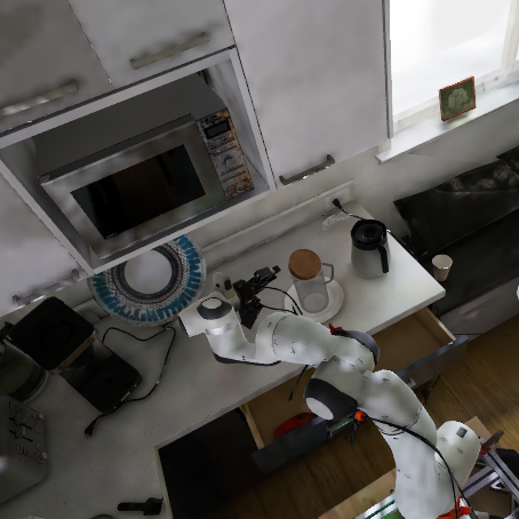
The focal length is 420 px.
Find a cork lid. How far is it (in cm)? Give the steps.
Position in the image: (308, 262)
Endpoints: (288, 264), (321, 264)
Apparent size = 321 − 288 = 33 px
Real size ≈ 11.4 cm
Depth = focal length × real size ÷ apparent size = 420 × 11.4 ÷ 33 = 145.1 cm
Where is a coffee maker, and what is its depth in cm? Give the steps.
Position in the image: (53, 328)
Endpoints: (30, 312), (125, 399)
Apparent size = √((125 − 30)² + (399 − 312)²) = 129 px
Real size ≈ 41.8 cm
Depth = focal length × real size ÷ apparent size = 420 × 41.8 ÷ 129 = 136.1 cm
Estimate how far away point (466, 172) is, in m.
2.13
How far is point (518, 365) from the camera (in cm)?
222.8
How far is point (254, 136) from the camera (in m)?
1.13
